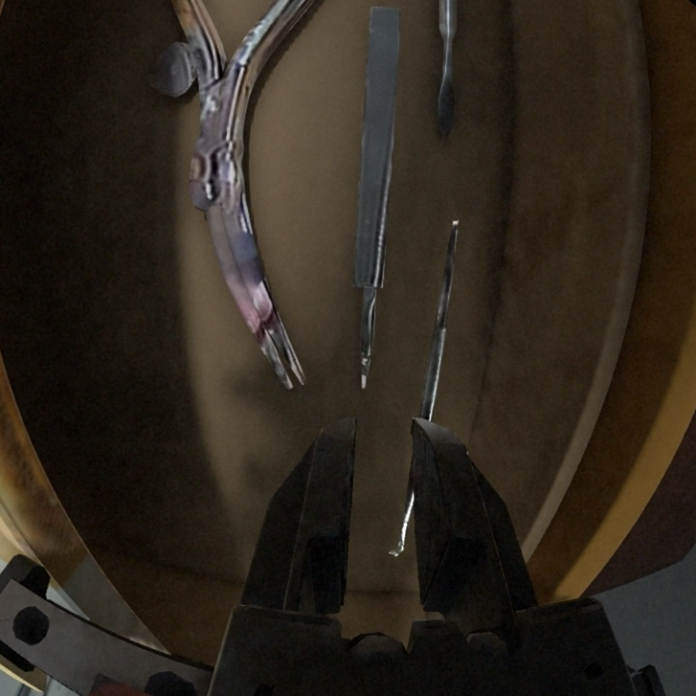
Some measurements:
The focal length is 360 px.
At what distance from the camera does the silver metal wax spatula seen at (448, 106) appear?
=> 0.091m
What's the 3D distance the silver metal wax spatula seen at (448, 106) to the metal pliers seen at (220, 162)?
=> 0.071m
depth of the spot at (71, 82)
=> 0.085m
